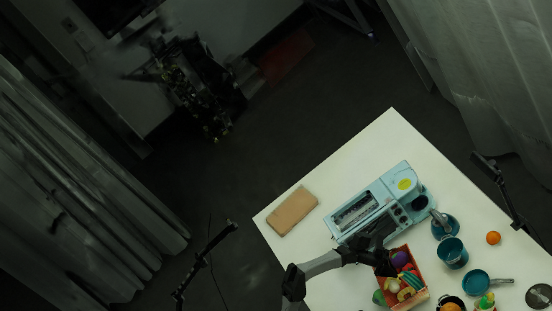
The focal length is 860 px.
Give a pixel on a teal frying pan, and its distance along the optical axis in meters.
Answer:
(474, 283), 3.472 meters

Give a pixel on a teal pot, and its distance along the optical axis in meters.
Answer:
[458,254], 3.601 meters

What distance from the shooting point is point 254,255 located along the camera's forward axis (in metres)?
5.386

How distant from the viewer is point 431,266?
3.637 metres

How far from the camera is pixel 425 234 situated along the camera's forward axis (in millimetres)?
3764

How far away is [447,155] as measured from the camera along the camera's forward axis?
16.643 ft

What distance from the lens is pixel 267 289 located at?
16.876 ft

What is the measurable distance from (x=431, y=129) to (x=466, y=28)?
1508 mm

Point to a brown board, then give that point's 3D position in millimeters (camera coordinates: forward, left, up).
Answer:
(282, 218), at (4288, -30, -312)

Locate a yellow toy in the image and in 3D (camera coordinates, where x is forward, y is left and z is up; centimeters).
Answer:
[394, 286], at (351.5, -48.1, -53.4)

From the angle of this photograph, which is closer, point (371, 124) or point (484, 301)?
point (484, 301)

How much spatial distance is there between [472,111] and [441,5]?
0.828 m

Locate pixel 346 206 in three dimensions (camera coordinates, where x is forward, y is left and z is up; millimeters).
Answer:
(3834, -311, -225)

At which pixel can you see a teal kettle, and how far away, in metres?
(449,229), 3.638 metres

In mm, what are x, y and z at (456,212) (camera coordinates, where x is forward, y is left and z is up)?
(3753, -785, -245)

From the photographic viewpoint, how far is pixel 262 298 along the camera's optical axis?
16.790 feet

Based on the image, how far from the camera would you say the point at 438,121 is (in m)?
5.289

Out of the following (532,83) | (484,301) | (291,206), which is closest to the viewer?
(484,301)

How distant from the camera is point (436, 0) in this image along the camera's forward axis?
396.6 centimetres

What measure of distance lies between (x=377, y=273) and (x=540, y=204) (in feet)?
4.611

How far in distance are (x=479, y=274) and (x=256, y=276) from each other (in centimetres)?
203.0

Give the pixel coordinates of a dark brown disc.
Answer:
(544, 295)

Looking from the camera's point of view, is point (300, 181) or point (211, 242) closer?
point (211, 242)
